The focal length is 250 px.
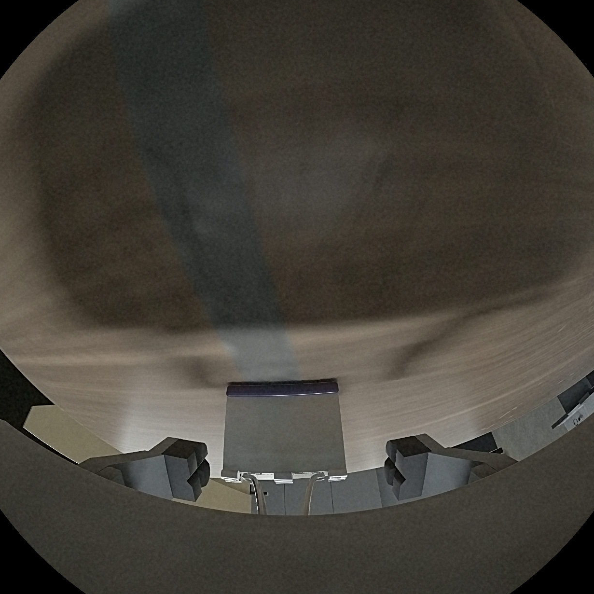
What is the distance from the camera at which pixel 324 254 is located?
0.06 m

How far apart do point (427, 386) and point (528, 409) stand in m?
0.23

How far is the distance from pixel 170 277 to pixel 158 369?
5.0 centimetres

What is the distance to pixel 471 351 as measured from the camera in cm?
9.3

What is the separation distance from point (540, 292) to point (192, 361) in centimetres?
14.8

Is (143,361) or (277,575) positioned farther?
(143,361)

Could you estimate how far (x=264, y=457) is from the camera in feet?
0.25

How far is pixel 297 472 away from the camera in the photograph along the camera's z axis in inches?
2.90

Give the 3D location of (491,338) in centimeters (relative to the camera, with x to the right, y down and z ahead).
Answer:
(8.7, 1.9, 8.9)

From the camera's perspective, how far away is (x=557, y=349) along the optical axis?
4.24 inches

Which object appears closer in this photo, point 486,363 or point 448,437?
point 486,363

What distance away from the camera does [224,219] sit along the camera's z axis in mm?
56

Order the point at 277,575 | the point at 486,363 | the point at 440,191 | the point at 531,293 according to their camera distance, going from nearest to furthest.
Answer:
the point at 277,575 → the point at 440,191 → the point at 531,293 → the point at 486,363

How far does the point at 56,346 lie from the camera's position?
85mm

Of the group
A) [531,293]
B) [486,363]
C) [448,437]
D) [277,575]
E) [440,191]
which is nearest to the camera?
[277,575]

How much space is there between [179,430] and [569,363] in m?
0.33

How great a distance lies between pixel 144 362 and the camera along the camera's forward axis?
0.09 meters

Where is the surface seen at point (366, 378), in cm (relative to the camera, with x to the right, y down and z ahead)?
(2.8, 3.4, 9.8)

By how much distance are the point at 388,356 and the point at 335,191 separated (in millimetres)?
65

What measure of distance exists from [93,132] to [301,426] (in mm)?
112

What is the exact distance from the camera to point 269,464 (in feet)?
0.25

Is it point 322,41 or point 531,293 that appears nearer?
point 322,41

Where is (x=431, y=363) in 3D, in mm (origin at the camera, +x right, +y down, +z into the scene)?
(57, 29, 95)
